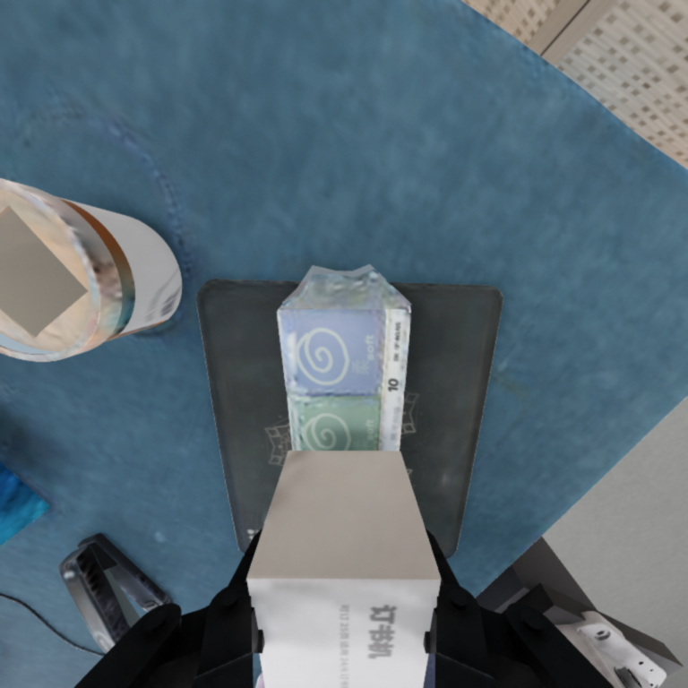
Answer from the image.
- Going by depth from the camera, is the jar at (x=144, y=292) the nearer one relative to the white box at (x=344, y=572)? Yes or no?
- No.
- Between point (x=455, y=614) and the black stapler at (x=94, y=563), how much farther out is the latter? (Unit: inches) Roughly is fine. Tell me briefly.
- Approximately 6 in.
- In terms of distance to the camera, which is greater: point (x=251, y=327) or point (x=349, y=460)? Tell me briefly.
- Point (x=251, y=327), by depth.
- Which is farther from the spot the photo was taken from, point (x=331, y=528) or point (x=415, y=382)? Tell me briefly.
- Point (x=415, y=382), I'd say.
